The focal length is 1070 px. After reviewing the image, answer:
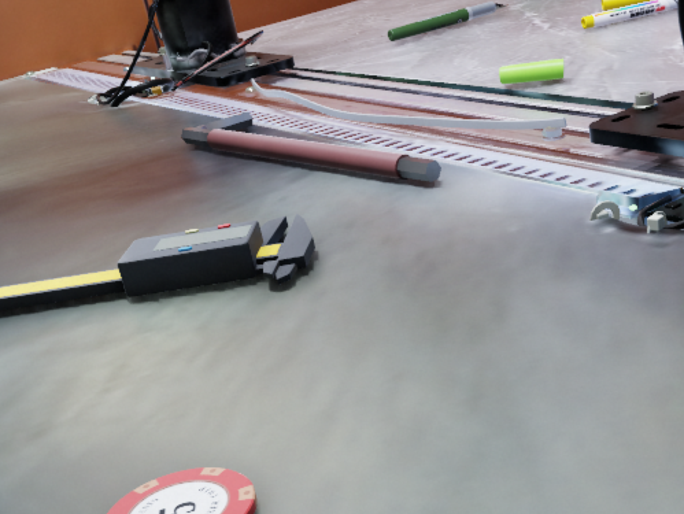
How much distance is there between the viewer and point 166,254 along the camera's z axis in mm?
433

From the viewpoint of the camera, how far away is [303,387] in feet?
1.098

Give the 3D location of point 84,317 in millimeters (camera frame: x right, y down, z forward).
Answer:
(-102, 25, 434)

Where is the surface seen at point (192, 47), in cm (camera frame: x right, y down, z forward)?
(-12.4, -17.5, 93.4)

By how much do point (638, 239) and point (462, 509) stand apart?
178 millimetres

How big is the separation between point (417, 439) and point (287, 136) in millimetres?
402

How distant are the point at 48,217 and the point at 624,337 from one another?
36.8cm

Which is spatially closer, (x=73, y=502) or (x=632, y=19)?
(x=73, y=502)

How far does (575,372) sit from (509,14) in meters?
0.722

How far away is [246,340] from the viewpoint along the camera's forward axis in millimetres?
379

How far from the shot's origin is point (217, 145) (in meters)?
0.654

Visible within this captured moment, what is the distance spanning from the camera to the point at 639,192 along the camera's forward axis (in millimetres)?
468

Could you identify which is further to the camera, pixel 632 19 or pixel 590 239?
pixel 632 19

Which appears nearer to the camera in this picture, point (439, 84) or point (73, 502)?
point (73, 502)

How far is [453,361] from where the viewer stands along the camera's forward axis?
33.1 cm

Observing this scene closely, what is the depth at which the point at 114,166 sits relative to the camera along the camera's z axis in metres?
0.680

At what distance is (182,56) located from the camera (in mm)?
935
